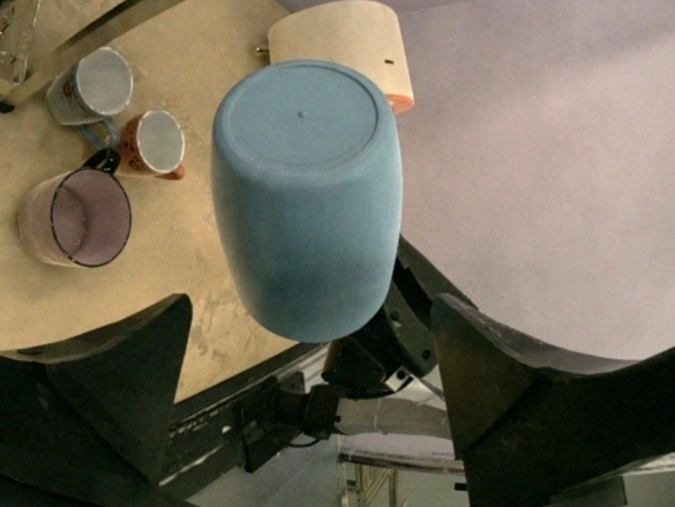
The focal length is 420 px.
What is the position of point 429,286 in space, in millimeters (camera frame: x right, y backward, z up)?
(54, -244, -20)

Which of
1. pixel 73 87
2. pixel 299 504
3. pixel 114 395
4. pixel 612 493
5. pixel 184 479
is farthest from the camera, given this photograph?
pixel 299 504

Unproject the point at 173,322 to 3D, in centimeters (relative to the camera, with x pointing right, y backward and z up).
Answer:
(-5.4, -13.1, -2.3)

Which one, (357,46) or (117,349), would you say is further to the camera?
(357,46)

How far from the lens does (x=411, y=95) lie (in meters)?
0.685

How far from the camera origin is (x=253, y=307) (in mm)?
176

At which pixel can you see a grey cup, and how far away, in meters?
[98,99], 0.380 meters

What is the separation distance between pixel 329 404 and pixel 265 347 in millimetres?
165

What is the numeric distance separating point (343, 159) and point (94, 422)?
0.088m

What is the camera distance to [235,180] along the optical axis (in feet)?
0.358

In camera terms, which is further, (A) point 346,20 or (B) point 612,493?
(A) point 346,20

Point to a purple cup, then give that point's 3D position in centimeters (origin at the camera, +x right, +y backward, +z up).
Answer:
[70,232], at (-28.0, -38.4, 1.7)

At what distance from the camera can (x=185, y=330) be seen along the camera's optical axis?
0.143 meters

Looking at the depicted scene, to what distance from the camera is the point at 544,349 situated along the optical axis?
0.286 feet

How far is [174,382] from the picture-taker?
132 mm

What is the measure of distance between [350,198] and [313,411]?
0.580m

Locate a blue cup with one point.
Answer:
(295, 164)

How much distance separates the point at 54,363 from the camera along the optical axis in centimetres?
6.5

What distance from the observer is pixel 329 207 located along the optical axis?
11.0 centimetres

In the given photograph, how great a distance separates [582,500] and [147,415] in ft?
0.367
